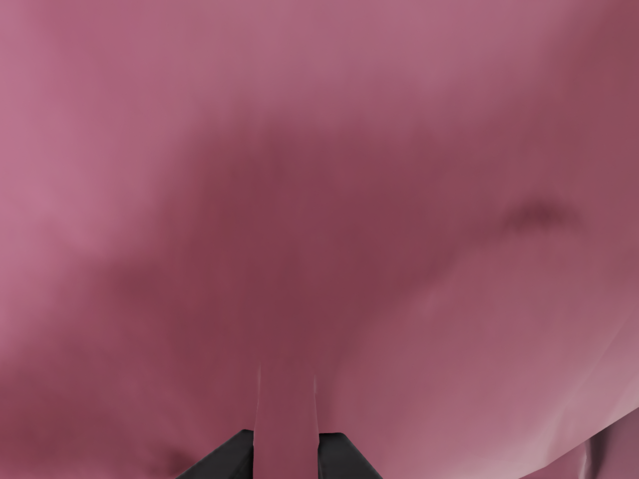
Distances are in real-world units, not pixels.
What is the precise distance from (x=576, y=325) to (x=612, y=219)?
0.057ft

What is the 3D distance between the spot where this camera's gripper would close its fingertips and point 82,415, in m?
0.042

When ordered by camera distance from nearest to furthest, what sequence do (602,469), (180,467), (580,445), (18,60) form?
(18,60) → (180,467) → (580,445) → (602,469)

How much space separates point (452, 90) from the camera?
60mm

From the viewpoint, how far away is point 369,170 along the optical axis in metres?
0.065

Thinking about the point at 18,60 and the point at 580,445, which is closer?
the point at 18,60

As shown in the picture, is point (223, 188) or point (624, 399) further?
point (624, 399)

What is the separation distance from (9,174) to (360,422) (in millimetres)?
65

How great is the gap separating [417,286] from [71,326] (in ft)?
0.194

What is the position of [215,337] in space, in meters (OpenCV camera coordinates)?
(-0.017, 0.016, 0.073)

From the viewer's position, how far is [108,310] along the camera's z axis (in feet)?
0.252

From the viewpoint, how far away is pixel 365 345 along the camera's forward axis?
0.218 feet

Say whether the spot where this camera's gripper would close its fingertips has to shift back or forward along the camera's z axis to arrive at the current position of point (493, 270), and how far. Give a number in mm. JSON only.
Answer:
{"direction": "back", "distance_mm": 17}

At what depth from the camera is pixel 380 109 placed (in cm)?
6.1

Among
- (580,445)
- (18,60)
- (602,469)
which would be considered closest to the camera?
(18,60)

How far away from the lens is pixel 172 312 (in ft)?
0.247

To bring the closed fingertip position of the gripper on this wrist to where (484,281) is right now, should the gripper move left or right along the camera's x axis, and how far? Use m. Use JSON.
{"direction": "right", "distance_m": 0.029}

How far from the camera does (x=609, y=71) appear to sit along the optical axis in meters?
0.059

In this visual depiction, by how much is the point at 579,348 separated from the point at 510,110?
4.1 cm

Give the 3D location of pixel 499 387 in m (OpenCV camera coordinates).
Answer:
(0.029, 0.024, 0.072)

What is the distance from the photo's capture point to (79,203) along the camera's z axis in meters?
0.068

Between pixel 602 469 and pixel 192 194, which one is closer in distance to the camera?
pixel 192 194

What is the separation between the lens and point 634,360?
0.285 feet

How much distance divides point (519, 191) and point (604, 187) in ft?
0.040

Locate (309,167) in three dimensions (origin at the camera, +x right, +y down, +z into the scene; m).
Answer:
(-0.001, -0.010, 0.065)

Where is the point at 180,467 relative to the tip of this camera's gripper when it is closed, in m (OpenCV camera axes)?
(-0.022, 0.005, 0.004)
